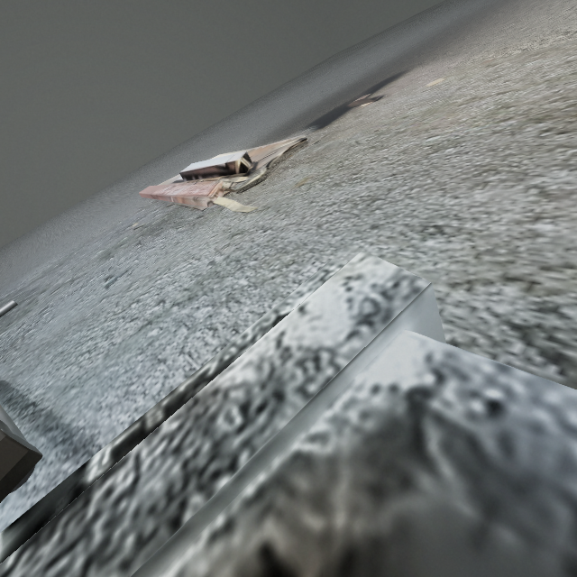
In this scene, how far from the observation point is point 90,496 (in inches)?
3.89

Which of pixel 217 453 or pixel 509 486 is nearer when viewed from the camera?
pixel 509 486

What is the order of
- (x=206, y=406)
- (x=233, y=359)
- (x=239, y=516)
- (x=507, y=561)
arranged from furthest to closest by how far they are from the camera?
(x=233, y=359)
(x=206, y=406)
(x=239, y=516)
(x=507, y=561)

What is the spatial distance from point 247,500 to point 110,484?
4.8 centimetres

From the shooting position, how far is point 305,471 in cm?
8.4

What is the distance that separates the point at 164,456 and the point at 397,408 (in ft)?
0.241

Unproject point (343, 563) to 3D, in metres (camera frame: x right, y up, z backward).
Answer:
(0.012, -0.058, -0.066)

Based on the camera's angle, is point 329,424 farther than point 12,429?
No

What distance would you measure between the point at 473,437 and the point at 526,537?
0.019 meters

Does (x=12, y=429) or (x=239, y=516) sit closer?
(x=239, y=516)

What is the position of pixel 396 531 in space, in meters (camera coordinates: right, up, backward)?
(0.023, -0.052, -0.066)

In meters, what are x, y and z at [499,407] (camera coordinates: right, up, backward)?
(0.052, -0.029, -0.076)

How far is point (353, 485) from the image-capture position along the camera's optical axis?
76 mm

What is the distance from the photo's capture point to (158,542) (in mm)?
79

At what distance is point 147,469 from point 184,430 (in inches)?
0.58

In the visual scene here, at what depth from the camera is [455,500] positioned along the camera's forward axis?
66mm

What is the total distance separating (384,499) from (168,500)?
59mm

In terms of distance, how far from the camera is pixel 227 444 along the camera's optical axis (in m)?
0.092

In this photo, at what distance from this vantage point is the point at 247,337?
144 millimetres

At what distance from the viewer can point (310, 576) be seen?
66 mm

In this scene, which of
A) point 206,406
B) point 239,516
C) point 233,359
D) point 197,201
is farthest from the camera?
point 197,201

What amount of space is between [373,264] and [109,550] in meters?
0.124

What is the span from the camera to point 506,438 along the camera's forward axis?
0.232 ft
